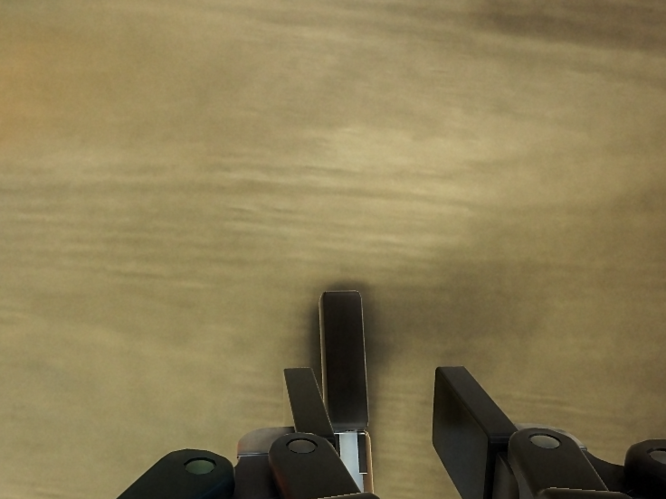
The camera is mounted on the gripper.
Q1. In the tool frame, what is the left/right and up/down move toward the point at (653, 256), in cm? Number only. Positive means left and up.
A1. [-10.0, 2.4]

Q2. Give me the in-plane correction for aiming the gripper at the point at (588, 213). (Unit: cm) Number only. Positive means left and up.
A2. [-8.1, 3.7]

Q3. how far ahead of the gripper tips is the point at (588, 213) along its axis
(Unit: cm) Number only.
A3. 6.1

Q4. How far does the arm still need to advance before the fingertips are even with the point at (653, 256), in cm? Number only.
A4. 5.5

